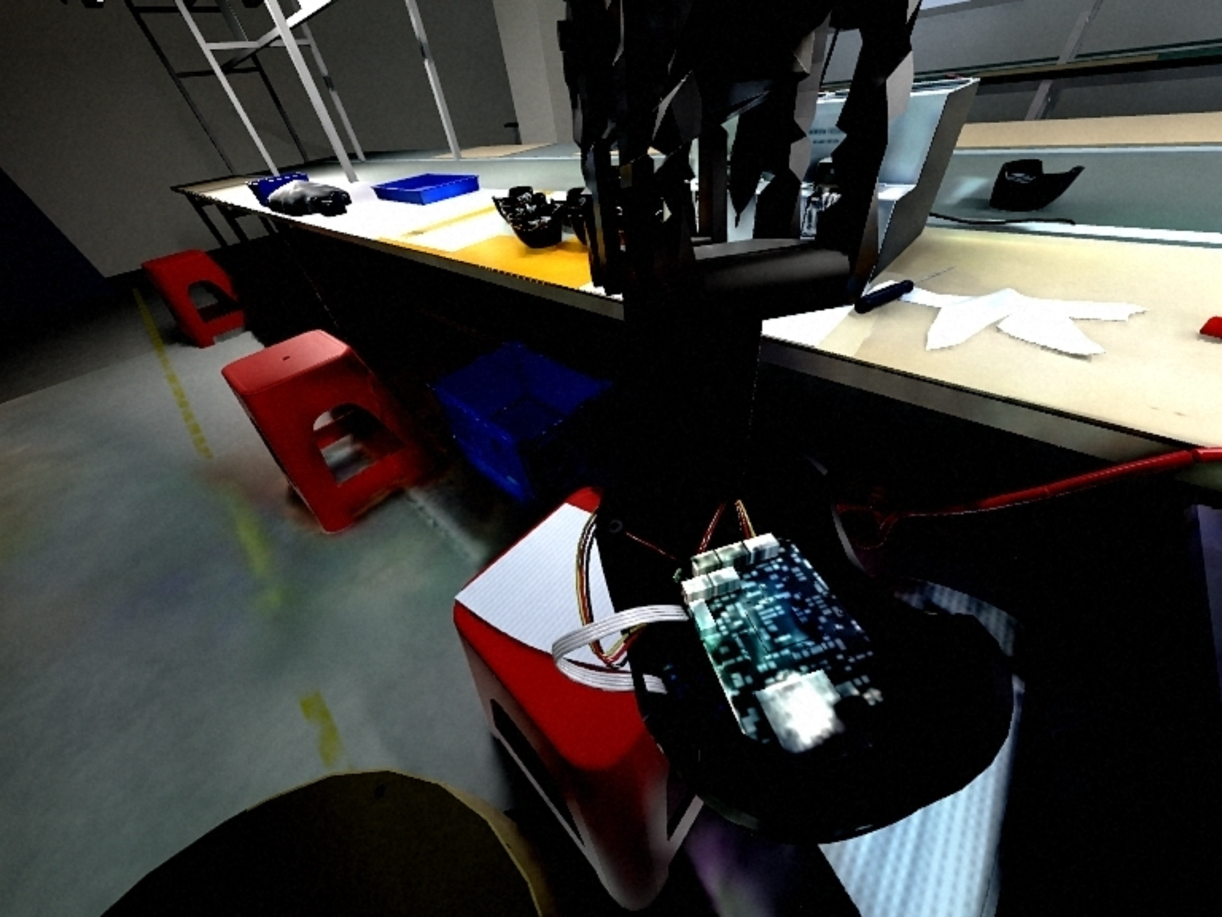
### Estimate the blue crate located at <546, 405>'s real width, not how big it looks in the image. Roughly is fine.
47 centimeters

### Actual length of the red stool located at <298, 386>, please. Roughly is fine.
52 centimeters

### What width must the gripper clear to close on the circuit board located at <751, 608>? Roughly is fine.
4 centimeters

